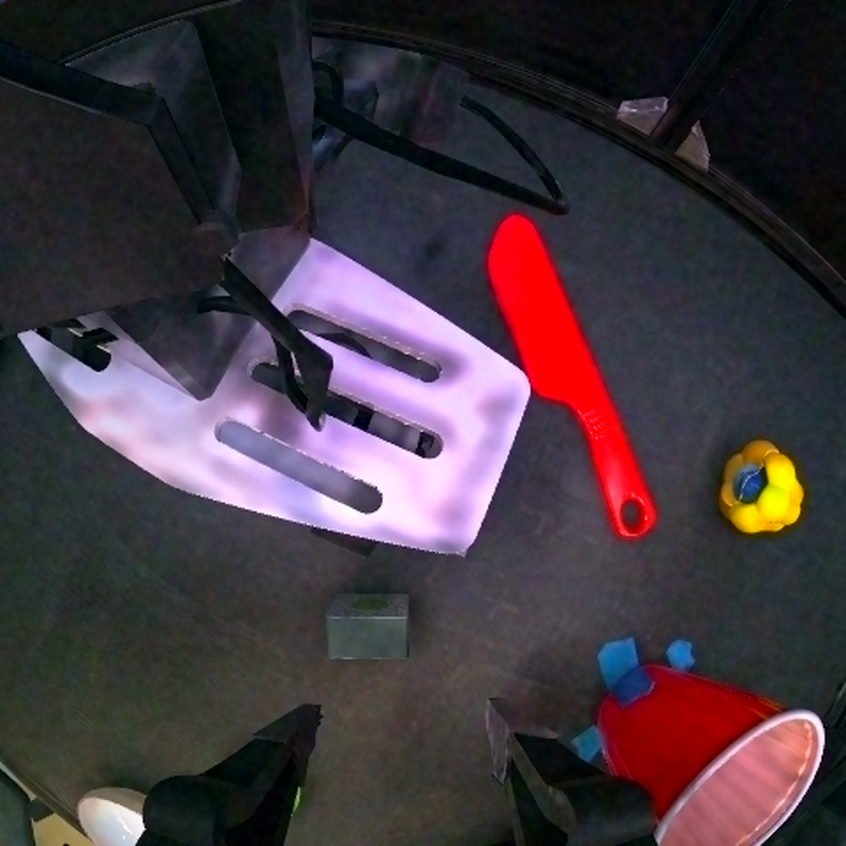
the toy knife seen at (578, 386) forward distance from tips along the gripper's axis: 90 mm.
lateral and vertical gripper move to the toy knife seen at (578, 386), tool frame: 92 mm to the right, 122 mm up.
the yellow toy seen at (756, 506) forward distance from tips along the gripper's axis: 47 mm.
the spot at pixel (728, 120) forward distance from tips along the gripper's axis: 57 mm.
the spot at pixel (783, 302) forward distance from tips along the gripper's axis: 103 mm.
